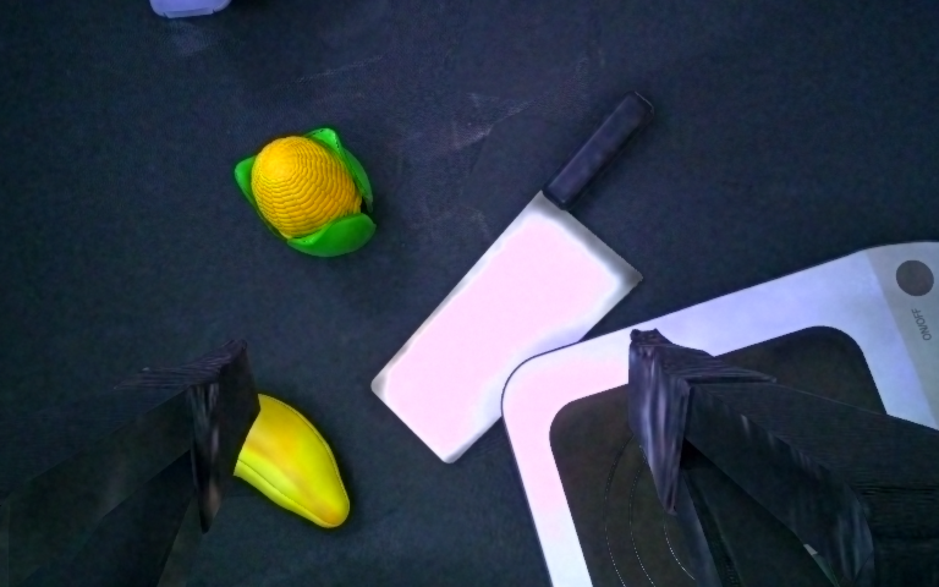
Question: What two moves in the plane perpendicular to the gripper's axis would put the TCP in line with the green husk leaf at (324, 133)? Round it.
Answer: Move the gripper 5 centimeters left and 4 centimeters down.

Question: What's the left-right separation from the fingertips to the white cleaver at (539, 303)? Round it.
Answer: 3 centimeters right, roughly.

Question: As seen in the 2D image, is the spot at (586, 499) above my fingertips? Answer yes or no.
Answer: No.

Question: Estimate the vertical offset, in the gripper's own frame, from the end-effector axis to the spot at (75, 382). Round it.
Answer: For the arm to point straight at the spot at (75, 382), its up/down shift in the gripper frame is 17 centimeters down.

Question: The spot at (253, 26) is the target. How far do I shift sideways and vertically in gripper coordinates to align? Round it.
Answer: Aligning the claw with the spot at (253, 26) in gripper coordinates takes 10 centimeters left and 3 centimeters down.

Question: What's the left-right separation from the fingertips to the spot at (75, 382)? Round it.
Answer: 18 centimeters left, roughly.

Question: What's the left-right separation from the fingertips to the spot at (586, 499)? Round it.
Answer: 5 centimeters right, roughly.

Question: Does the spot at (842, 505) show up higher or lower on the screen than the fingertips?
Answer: In the image, the spot at (842, 505) appears lower than the fingertips.

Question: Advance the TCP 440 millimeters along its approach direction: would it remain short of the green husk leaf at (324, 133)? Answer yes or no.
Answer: no

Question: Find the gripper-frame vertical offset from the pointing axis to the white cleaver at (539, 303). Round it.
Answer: The gripper should go 11 centimeters down.

